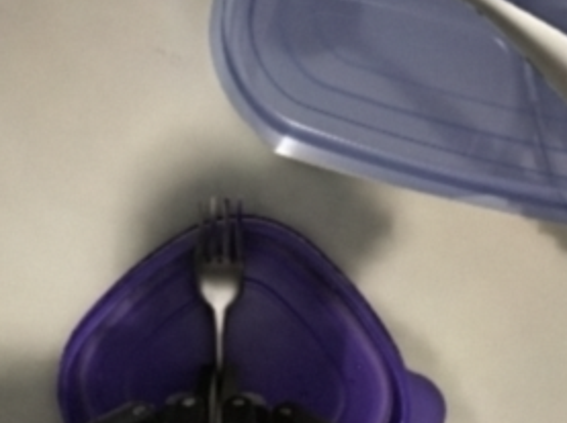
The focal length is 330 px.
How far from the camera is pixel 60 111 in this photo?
16.5cm

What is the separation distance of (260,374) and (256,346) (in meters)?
0.016

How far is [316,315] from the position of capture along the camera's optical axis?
17.7 cm

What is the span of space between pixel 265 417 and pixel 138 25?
0.198 m

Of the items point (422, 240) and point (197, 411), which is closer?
point (197, 411)

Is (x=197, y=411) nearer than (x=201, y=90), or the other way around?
(x=197, y=411)

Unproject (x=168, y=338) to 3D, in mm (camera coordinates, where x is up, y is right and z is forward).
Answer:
(-70, -64, 164)

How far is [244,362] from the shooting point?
0.556ft

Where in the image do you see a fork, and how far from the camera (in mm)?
(222, 280), 166 mm

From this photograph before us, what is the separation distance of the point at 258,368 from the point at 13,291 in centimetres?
14.0

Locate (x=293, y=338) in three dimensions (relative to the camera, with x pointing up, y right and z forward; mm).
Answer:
(-71, 2, 175)

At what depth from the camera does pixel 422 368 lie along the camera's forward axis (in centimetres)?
18.7

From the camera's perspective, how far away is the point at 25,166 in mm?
160

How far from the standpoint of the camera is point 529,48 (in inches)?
4.33

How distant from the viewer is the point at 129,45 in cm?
17.3

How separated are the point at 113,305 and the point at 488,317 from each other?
19.9cm

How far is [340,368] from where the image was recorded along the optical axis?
0.583 feet
